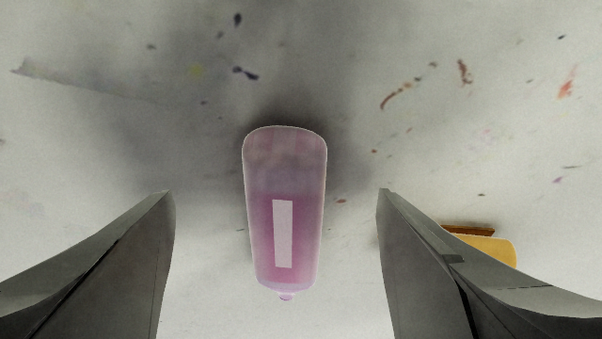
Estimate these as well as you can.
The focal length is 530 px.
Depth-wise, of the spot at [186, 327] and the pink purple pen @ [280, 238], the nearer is the pink purple pen @ [280, 238].
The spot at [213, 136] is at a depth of 0.146 metres.
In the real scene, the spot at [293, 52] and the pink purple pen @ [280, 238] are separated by 0.064 metres, point to point.
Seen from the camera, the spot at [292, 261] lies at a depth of 0.175 metres.
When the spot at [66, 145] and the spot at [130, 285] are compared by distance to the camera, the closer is the spot at [130, 285].
